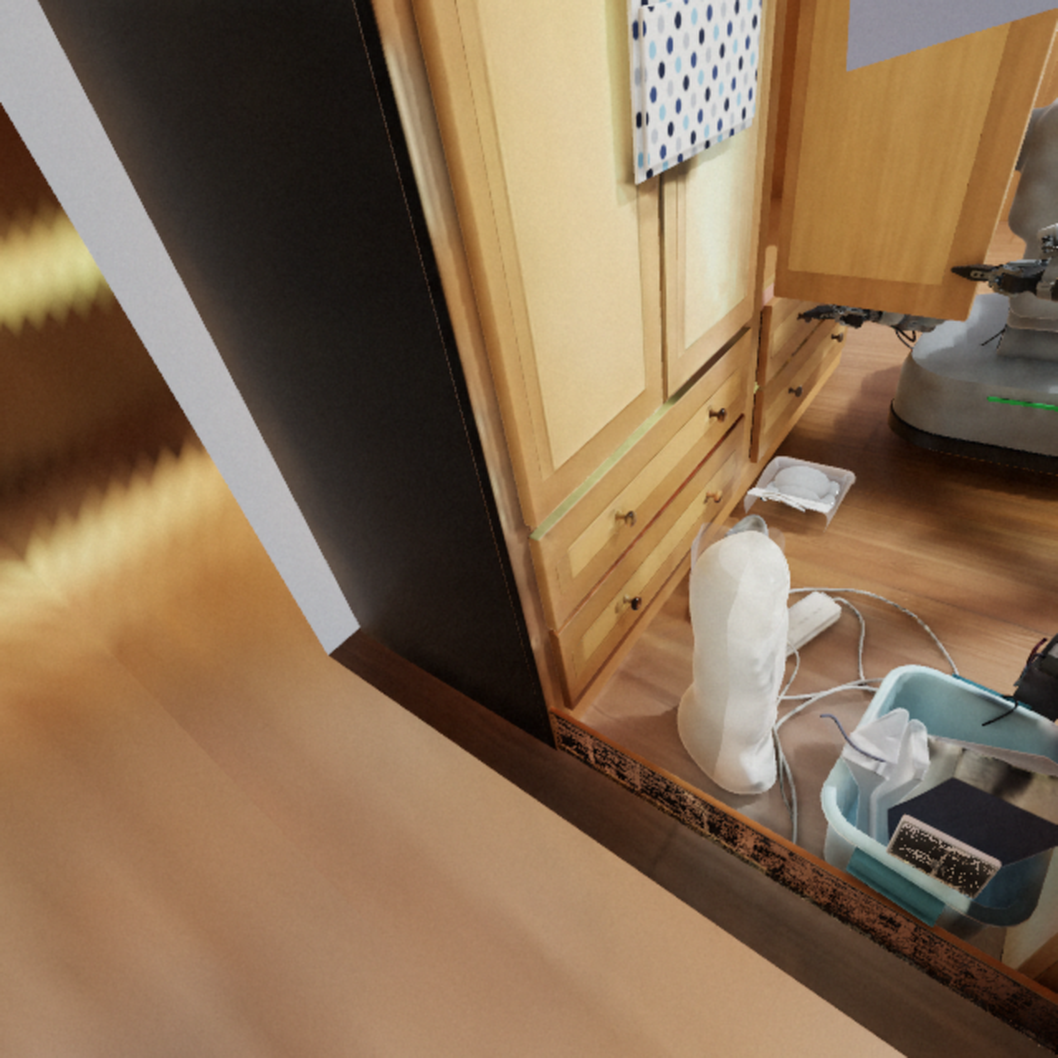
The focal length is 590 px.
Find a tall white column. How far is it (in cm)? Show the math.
Location: (746, 640)
Edges: (692, 655), (785, 662)
Size in pixels = sqrt((785 - 692)**2 + (662 - 655)**2) = 93 px
True size ~ 13.3 cm
Distance from the camera = focal length * true size / size in pixels = 590 * 13.3 / 93 = 84.4 cm
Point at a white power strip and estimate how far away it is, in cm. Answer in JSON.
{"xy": [812, 609], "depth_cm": 123.8}
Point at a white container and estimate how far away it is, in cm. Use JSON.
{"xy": [827, 481], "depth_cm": 148.0}
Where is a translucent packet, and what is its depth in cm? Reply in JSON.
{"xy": [873, 754], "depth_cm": 80.1}
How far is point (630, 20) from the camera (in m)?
0.623
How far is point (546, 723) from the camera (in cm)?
107.1
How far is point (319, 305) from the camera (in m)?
0.727
